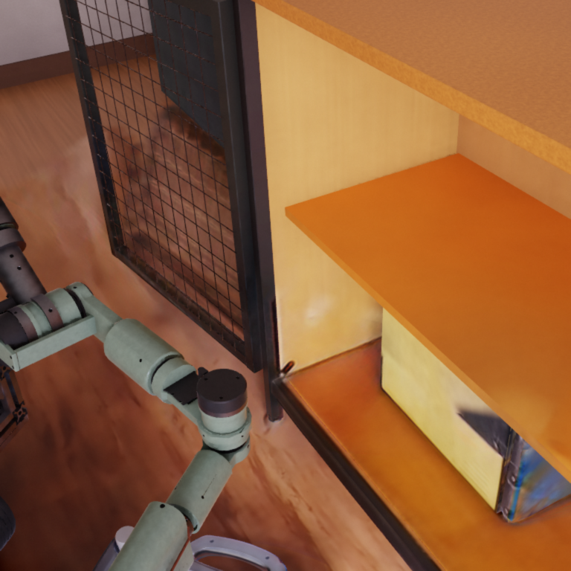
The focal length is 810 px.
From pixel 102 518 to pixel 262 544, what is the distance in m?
0.27

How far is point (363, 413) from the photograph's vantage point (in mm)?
1357

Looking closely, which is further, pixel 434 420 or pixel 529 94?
pixel 434 420

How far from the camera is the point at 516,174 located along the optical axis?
1.25 m

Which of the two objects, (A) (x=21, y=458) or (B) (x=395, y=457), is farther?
(A) (x=21, y=458)

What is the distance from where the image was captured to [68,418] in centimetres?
153.6

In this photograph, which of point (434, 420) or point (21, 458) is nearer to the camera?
point (434, 420)

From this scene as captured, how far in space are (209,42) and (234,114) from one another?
120.3cm

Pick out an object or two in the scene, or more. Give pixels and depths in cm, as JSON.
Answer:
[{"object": "mesh door", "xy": [229, 94], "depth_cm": 112.4}]

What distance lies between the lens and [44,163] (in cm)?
242.2

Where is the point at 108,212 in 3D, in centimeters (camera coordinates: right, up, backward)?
(-36.7, 15.2, -169.0)

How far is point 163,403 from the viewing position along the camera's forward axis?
155.5 cm

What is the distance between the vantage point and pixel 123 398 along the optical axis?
5.159 ft

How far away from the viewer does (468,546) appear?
1.13 metres

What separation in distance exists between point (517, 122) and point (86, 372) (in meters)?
1.20

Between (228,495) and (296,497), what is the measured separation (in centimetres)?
11.4

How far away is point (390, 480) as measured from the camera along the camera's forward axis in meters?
1.24

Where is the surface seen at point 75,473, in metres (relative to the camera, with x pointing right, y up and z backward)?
(-0.367, -0.330, -1.422)
